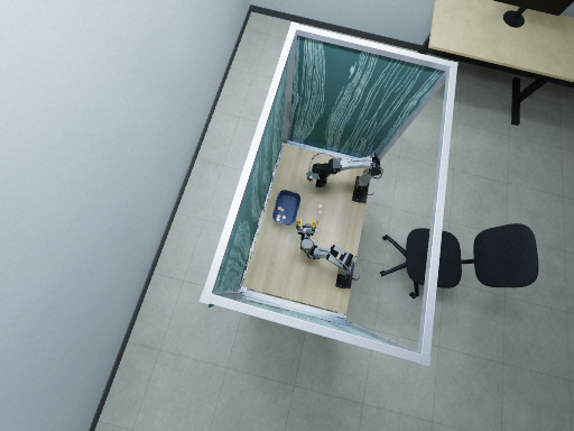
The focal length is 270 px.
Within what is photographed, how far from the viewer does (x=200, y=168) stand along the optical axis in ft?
9.18

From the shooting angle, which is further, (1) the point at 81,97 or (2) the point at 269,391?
(2) the point at 269,391

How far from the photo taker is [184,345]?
236.0cm

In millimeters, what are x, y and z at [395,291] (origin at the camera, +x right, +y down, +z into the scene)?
(1024, 717, 2566)

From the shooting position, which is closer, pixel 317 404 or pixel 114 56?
pixel 114 56

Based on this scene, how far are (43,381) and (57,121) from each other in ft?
4.65

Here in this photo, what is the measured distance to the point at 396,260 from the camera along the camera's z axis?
2.64 m

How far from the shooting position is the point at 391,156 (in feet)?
9.65

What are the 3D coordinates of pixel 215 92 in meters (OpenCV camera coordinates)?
(-0.769, -1.326, 2.928)

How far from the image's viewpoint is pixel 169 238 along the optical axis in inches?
102.20

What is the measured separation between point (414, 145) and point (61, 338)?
3.40 m

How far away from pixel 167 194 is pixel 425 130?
9.196 feet

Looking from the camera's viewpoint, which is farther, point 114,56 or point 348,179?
point 348,179

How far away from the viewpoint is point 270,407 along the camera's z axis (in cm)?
226.7

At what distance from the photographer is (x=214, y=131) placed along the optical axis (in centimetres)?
291.7

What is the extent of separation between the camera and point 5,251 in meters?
1.13

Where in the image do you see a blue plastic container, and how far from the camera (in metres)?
(288, 204), 1.949 metres

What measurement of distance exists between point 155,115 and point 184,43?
0.64 m
